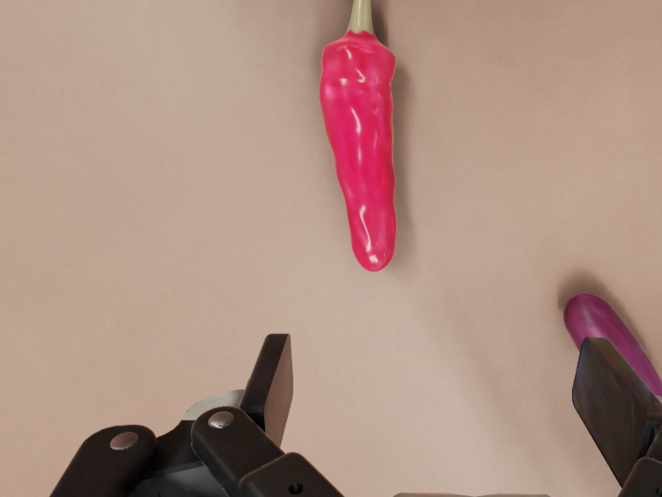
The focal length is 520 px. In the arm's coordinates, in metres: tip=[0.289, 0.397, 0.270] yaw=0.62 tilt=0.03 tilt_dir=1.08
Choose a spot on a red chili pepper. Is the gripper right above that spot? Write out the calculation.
Red chili pepper: pixel (355, 92)
Spot straight below the gripper: (396, 206)
Gap right in the image ~ -0.025 m
Gap up in the image ~ 0.074 m
Image right, in the arm's axes = (cos(yaw), sin(yaw)) = (cos(0.62), sin(0.62)) = (0.814, 0.581)
Image up, in the arm's axes = (-sin(yaw), cos(yaw)) = (-0.581, 0.814)
Move = gap right * image right + gap up * image up = -0.025 * (0.814, 0.581) + 0.074 * (-0.581, 0.814) = (-0.063, 0.046) m
New position = tip + move = (0.289, 0.397) + (-0.063, 0.046) = (0.226, 0.443) m
Distance to move = sqrt((-0.063)**2 + 0.046**2) = 0.078 m
Lined up (within 0.02 m)? 0.078 >= 0.02, so no
